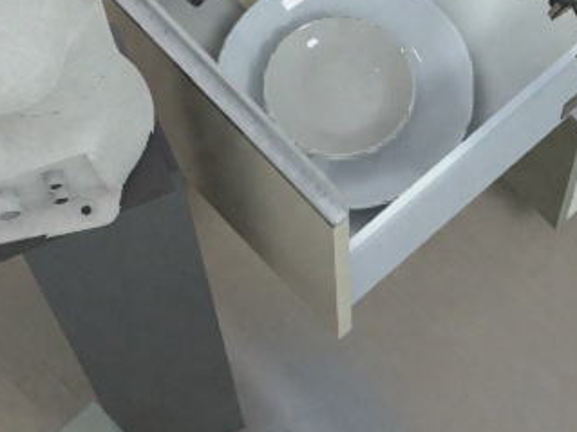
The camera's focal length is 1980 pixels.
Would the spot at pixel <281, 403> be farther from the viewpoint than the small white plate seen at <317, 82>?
yep
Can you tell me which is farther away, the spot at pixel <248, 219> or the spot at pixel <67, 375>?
the spot at pixel <67, 375>
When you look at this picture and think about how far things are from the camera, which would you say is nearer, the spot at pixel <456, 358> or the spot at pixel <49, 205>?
the spot at pixel <49, 205>
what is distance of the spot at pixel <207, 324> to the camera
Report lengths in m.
roughly 1.96 m
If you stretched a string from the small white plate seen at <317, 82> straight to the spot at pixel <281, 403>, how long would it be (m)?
roughly 0.55 m
